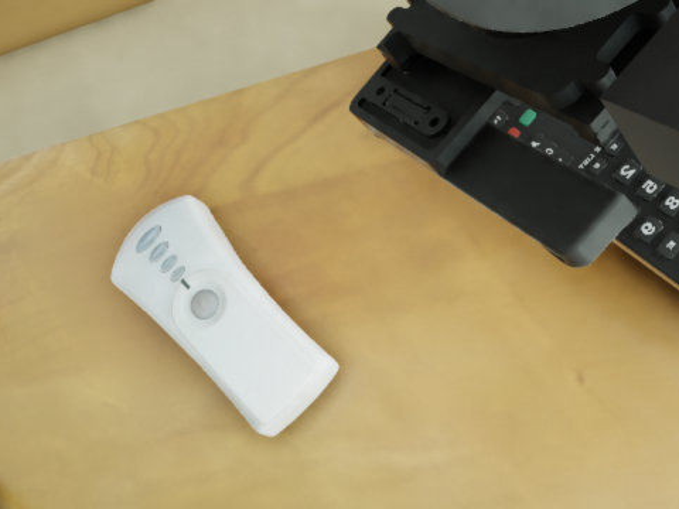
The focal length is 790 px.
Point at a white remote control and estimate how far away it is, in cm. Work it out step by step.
Pixel: (222, 294)
Edges: (185, 351), (257, 281)
Apparent span = √((257 − 185)² + (351 − 281)²) = 100 px
Real span ≈ 4.8 cm
Distance = focal length × real span ÷ apparent span = 790 × 4.8 ÷ 100 = 37.9 cm
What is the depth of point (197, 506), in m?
0.392
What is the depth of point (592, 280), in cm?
34.6
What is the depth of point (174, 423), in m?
0.408
